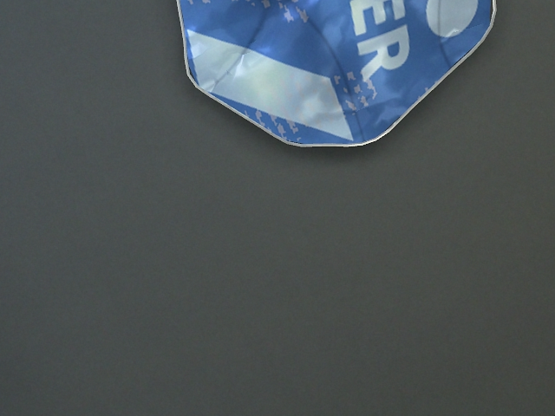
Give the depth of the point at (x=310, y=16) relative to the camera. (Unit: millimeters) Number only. 184
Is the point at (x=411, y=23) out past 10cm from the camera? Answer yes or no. Yes.
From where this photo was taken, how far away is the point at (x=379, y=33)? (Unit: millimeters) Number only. 186
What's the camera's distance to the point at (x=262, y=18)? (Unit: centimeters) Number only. 18.9
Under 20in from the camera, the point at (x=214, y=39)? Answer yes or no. Yes.
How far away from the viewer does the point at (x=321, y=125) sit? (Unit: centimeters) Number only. 19.9
